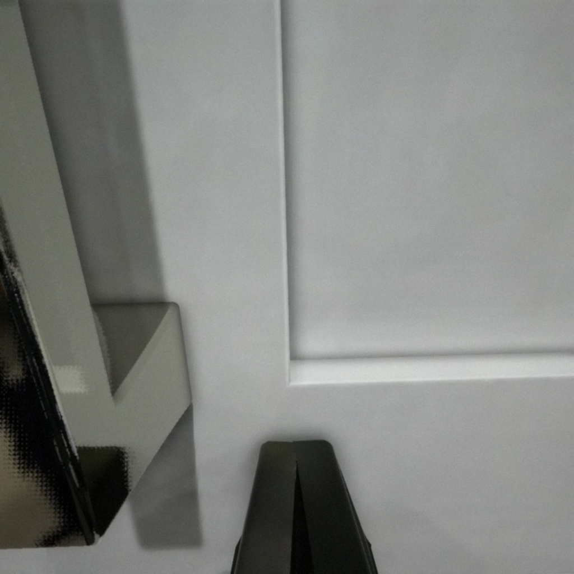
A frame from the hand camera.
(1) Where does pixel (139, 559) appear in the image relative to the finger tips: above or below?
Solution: Below.
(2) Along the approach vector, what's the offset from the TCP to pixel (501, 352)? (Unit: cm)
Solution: About 0.7 cm.
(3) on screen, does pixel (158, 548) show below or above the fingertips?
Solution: Below.
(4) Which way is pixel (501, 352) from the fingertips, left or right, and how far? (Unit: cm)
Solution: 4.2 cm to the right.
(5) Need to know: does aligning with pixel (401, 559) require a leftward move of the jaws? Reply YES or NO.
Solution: NO.
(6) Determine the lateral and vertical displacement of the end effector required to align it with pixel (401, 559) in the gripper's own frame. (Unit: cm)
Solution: 2.5 cm to the right, 2.5 cm down.
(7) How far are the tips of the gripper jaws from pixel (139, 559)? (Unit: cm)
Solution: About 4.3 cm.
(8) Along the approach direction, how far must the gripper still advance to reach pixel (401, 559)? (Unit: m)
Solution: About 0.008 m.
